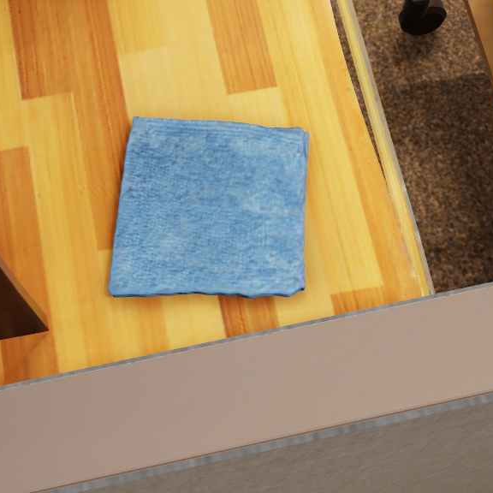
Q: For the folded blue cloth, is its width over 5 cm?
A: yes
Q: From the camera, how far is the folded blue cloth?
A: 59.9 cm
